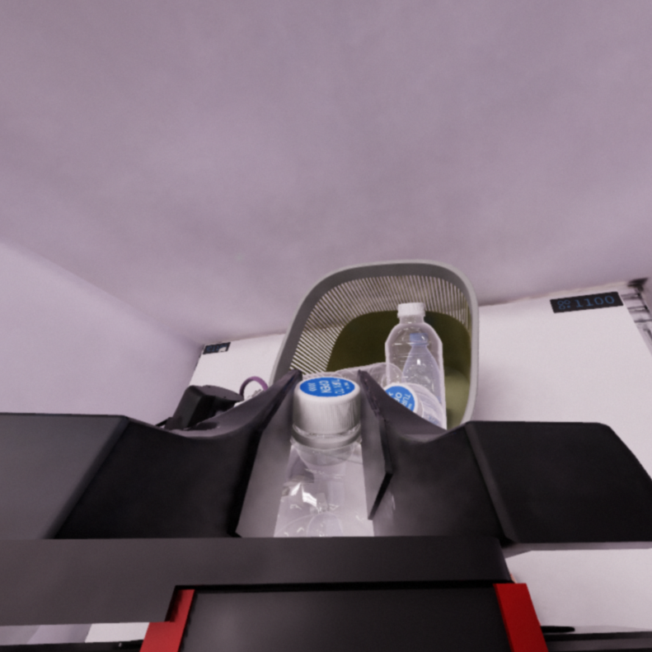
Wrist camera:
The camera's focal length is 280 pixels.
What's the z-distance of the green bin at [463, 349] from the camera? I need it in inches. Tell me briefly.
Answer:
Approximately 17.8 inches.
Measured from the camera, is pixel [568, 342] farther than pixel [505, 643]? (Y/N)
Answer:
Y.
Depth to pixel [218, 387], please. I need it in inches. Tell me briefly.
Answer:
Around 16.7 inches.
